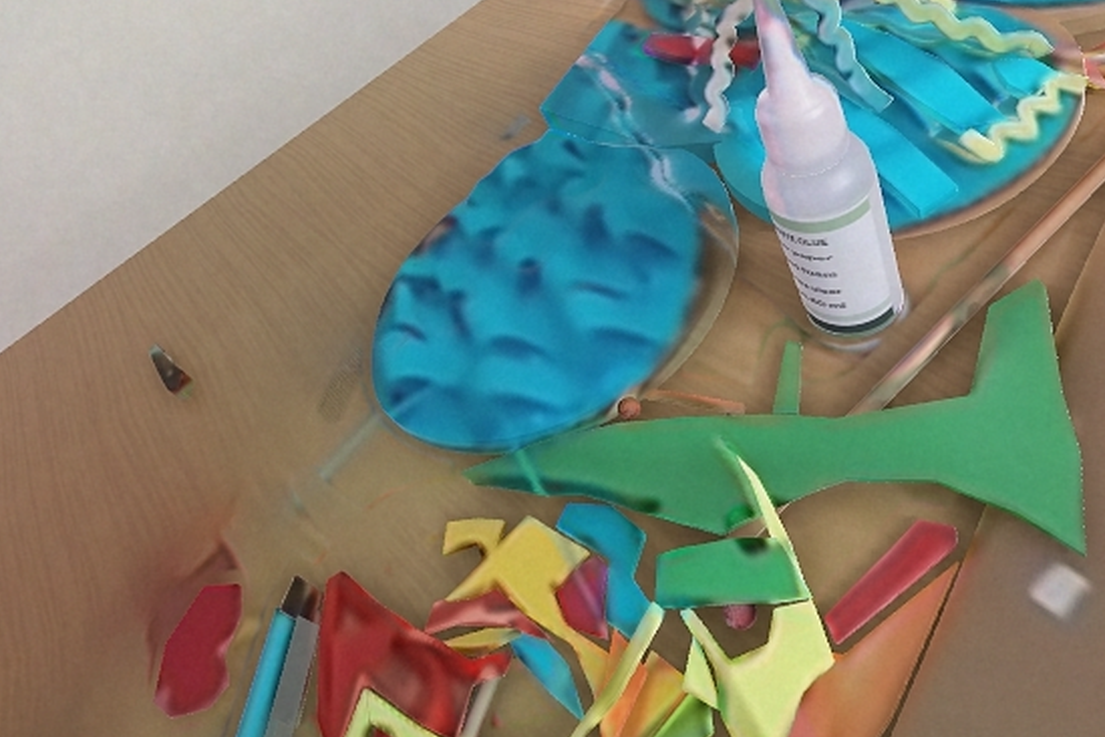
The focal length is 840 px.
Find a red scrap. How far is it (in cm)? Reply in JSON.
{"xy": [196, 667], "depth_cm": 28.2}
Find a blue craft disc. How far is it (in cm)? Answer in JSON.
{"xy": [542, 351], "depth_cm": 31.3}
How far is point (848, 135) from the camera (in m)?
0.236
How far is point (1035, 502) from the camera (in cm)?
21.2
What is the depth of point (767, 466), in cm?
24.8
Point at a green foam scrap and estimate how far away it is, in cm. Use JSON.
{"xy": [1031, 452], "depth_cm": 22.2}
